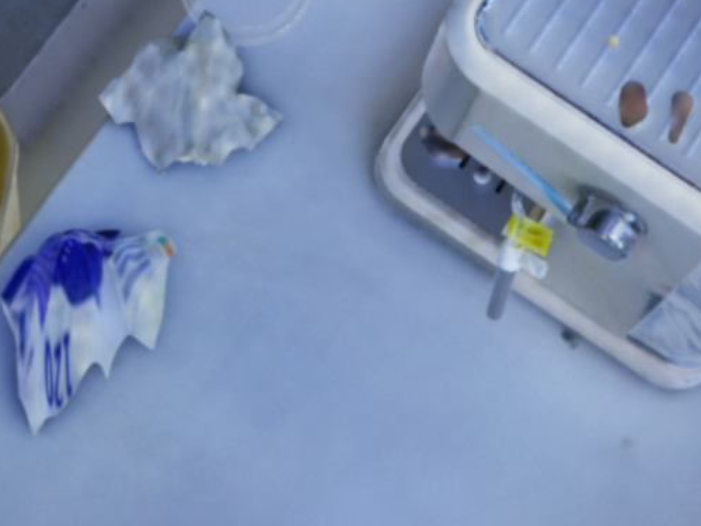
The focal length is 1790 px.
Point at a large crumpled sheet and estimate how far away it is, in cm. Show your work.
Location: (189, 108)
Opposite edges: (146, 40), (225, 159)
Size in the image = √((225 − 146)² + (159 − 40)²) = 143 px
Physical size ≈ 9.6 cm
Distance = focal length × physical size ÷ size in the image = 1790 × 9.6 ÷ 143 = 120.2 cm
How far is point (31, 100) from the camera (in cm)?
182.8
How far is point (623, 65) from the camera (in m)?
0.902
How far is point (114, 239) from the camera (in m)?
1.130
